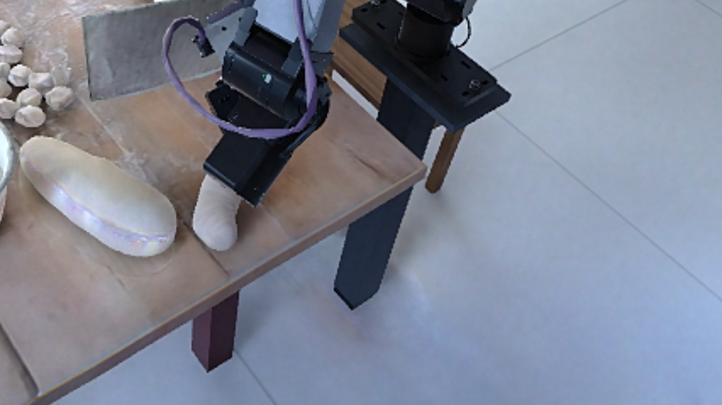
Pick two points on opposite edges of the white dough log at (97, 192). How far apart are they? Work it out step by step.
Actual size: about 7.2 cm
Edge pixels: (76, 225), (115, 166)
Size in the image = sqrt((115 - 76)^2 + (225 - 166)^2) = 71 px
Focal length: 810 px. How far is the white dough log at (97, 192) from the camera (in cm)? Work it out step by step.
Depth = focal length * actual size / size in the image = 810 * 7.2 / 71 = 82.1 cm
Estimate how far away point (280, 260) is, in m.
0.83
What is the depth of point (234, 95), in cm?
81.0
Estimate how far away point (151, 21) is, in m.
0.85
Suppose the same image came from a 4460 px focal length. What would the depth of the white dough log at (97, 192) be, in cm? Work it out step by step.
Depth = focal length * actual size / size in the image = 4460 * 7.2 / 71 = 452.3 cm
